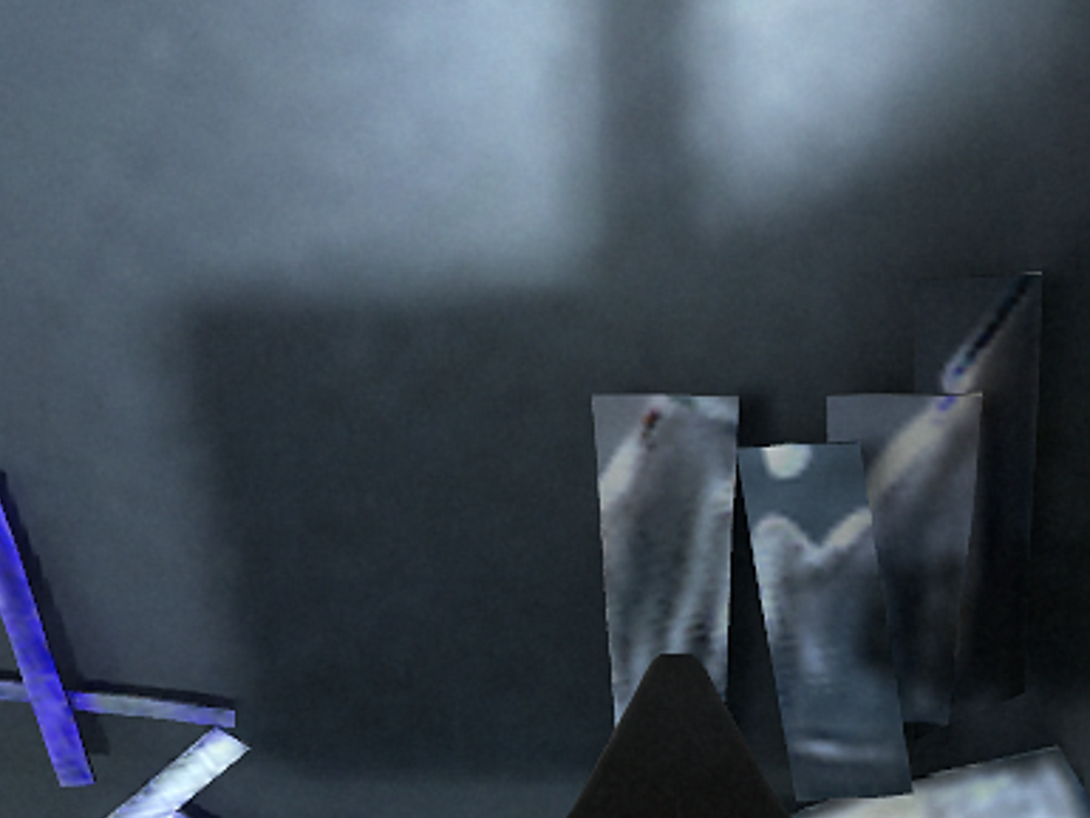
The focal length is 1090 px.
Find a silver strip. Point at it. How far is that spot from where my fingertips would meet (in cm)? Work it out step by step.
Where the fingertips would meet: at (676, 702), depth ≈ 11.3 cm
Silver strip: at (652, 584), depth ≈ 13.0 cm
Ahead = object depth - fingertip depth = 13.0 - 11.3 = 1.7 cm
Right of the fingertips ≈ -0.3 cm
Down from the fingertips ≈ -0.7 cm
Distance = √(ahead² + right² + down²) = √(1.7² + (-0.3)² + (-0.7)²) = 1.9 cm
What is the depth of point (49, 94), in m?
0.11
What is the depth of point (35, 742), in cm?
14.0
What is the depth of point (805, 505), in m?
0.12
